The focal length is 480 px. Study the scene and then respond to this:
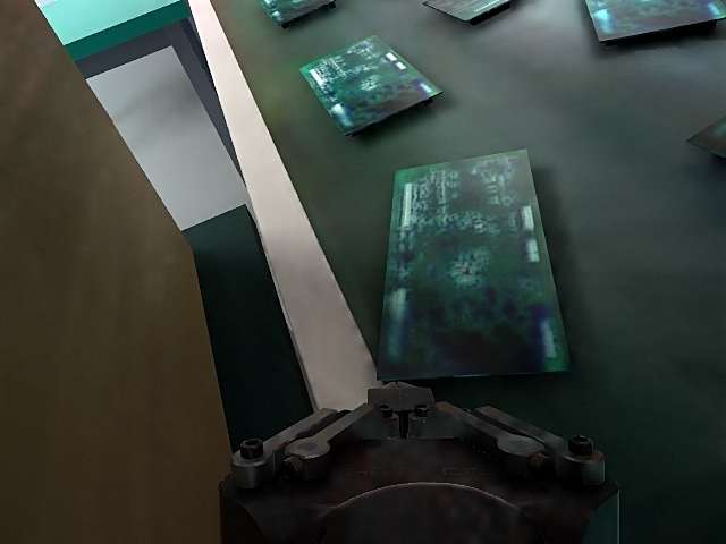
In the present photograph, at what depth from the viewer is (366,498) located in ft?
0.28

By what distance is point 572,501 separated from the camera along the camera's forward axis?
0.335 ft

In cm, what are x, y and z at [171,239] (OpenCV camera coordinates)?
(-14.8, -2.5, 36.9)

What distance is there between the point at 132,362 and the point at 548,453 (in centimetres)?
17.9

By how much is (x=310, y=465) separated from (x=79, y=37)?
122.1cm

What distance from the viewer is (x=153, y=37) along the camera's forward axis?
109.4cm

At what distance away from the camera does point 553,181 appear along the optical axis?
341 mm

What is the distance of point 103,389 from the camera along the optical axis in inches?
7.26

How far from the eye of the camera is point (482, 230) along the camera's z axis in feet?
1.02

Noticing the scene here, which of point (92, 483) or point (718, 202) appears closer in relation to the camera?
point (92, 483)

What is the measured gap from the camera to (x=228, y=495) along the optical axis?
0.351 feet

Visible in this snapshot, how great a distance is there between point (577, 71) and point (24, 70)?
41.1cm

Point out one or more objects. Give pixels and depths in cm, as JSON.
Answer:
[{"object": "green circuit board", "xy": [448, 303], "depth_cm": 27.9}]

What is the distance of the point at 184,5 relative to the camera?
104.3 centimetres

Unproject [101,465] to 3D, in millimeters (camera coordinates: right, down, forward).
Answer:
(-89, 66, 163)

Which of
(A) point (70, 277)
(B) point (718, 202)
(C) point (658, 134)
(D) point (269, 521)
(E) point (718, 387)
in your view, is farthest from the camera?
(C) point (658, 134)

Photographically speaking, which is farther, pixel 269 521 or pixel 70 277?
pixel 70 277

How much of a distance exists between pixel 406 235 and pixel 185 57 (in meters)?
1.05
